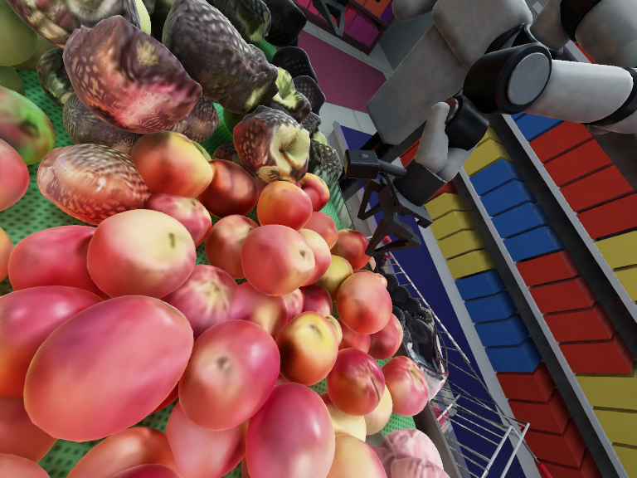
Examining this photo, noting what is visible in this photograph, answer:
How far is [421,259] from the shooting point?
1910 mm

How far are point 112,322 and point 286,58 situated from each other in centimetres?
55.5

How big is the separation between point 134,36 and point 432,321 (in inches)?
38.41

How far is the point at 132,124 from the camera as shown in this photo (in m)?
0.20

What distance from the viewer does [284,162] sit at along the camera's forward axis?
30.2 cm

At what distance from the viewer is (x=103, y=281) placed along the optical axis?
178mm

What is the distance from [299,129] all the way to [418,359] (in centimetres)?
73.3

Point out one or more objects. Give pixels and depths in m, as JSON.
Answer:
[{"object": "shopping cart", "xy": [441, 416], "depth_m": 0.743}, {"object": "red apple", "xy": [366, 291], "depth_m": 0.307}, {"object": "speckled apple", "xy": [289, 144], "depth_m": 0.294}]

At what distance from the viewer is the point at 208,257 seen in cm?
27.8

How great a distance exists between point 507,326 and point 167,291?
222.2 centimetres

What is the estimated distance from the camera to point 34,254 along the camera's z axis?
17.5cm

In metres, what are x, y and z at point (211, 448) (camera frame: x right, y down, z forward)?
(-0.083, 0.162, 0.187)

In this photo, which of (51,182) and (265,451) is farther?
(51,182)

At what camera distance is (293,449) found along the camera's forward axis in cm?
17.0

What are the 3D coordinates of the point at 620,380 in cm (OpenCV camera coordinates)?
(166.9, 78.0, 133.0)

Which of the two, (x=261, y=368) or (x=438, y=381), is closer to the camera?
(x=261, y=368)

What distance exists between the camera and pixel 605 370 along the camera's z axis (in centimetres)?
137.3

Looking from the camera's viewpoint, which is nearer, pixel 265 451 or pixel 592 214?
pixel 265 451
